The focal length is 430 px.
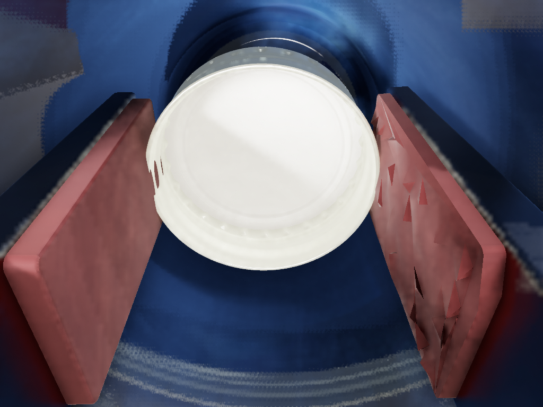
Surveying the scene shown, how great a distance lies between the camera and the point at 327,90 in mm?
74

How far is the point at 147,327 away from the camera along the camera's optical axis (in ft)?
0.265

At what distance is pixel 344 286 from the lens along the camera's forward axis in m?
0.101

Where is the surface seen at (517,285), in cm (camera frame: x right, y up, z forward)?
(2.0, -0.7, 3.5)

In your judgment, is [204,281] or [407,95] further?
[204,281]

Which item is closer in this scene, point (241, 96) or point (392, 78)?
point (241, 96)

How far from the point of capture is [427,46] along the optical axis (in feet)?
0.223

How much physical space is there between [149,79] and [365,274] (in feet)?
0.227

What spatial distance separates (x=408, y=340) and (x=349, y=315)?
0.055 ft

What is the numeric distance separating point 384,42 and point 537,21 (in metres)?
0.055

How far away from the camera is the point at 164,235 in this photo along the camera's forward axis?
0.346ft

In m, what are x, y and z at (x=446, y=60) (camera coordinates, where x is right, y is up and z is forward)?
(0.027, 0.022, 0.065)

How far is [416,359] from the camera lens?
0.073 metres

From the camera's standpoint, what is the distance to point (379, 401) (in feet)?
0.232

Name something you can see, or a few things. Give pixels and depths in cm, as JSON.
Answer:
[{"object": "small whitish round container", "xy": [251, 195], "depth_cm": 8.7}]

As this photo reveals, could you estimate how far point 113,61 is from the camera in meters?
0.071

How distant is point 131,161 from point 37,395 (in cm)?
3.2

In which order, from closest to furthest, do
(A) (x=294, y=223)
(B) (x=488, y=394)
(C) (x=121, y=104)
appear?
(B) (x=488, y=394) < (C) (x=121, y=104) < (A) (x=294, y=223)
